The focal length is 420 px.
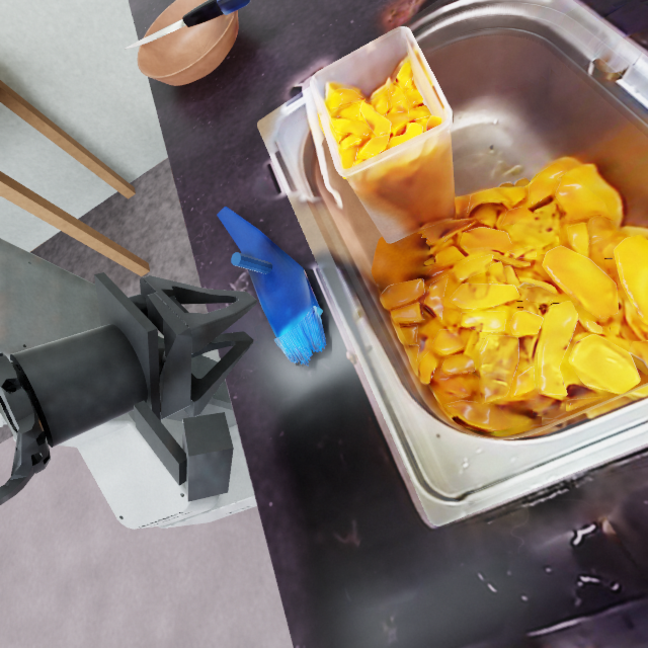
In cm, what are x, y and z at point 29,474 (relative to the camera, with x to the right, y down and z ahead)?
(-15.0, 7.6, 21.2)

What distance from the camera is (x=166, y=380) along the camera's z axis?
262 mm

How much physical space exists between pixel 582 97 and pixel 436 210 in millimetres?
177

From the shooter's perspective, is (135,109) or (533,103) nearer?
(533,103)

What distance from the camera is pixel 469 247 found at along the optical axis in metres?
0.507

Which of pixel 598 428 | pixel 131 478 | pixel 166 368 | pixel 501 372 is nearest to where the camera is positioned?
pixel 166 368

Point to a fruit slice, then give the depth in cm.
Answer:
[475,299], 41.5 cm

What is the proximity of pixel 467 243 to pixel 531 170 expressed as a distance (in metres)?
0.143

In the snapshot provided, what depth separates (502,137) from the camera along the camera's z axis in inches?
22.52

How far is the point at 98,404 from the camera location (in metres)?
0.235

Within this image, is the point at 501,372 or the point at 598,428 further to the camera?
the point at 501,372

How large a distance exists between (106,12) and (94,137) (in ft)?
1.686

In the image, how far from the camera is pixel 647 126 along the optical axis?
372 millimetres

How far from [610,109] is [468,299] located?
0.735 ft

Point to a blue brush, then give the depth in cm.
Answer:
(294, 309), 41.8 cm

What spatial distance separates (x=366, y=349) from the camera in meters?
0.390

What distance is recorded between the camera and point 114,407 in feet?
0.801

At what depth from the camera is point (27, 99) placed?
64.87 inches

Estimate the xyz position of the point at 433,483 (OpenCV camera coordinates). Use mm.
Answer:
(87, 126, 330)
